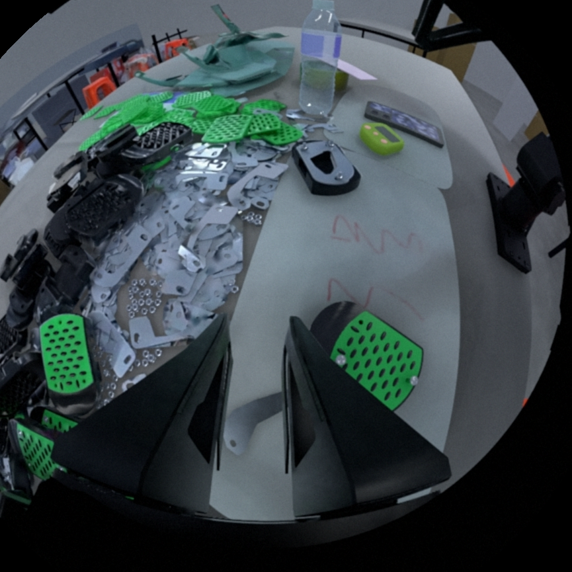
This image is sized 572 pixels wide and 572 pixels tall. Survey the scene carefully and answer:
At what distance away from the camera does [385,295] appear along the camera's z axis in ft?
0.745

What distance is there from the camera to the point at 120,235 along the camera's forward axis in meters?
0.233

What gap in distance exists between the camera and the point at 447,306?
0.225 meters

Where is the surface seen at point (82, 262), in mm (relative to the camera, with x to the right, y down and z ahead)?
(-226, -28, 202)

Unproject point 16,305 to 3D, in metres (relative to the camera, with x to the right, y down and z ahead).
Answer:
(-0.340, 0.024, 0.168)

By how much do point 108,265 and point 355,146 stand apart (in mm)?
375

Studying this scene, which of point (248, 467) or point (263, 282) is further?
point (263, 282)

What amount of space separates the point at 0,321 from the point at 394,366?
20.36 inches

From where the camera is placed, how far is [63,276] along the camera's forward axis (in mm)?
206

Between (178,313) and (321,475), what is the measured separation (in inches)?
7.96

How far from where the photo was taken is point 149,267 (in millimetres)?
231

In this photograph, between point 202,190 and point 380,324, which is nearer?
point 380,324

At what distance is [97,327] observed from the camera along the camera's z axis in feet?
0.652

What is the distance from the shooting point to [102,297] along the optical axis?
21.2 cm

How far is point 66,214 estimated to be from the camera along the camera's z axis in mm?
191

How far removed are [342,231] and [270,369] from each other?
0.160 m

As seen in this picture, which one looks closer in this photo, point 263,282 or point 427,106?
point 263,282
